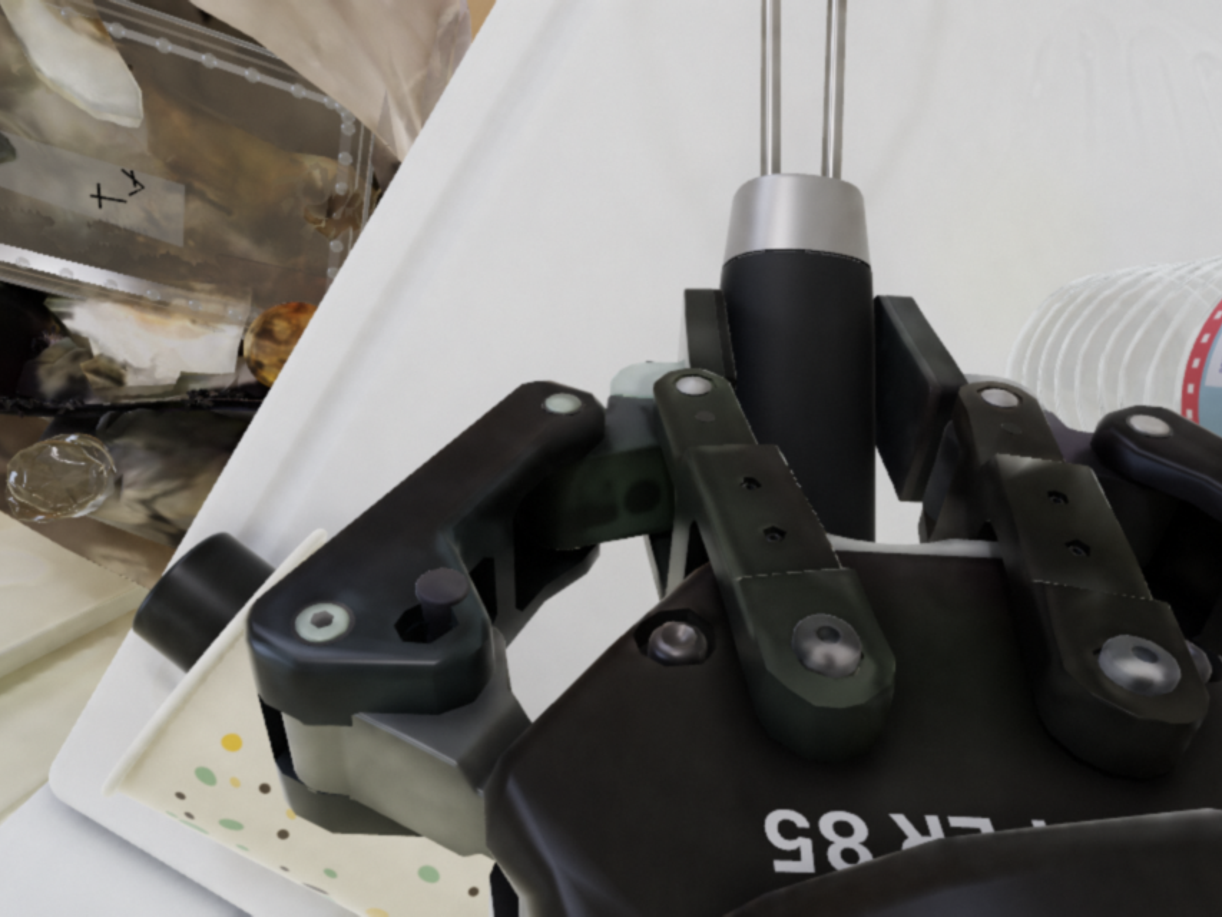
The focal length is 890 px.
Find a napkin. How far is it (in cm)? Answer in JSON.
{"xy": [128, 340], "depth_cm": 47.7}
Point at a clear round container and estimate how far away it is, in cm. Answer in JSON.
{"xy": [79, 482], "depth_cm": 42.0}
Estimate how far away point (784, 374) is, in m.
0.152
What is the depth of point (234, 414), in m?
0.486
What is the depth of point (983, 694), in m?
0.084
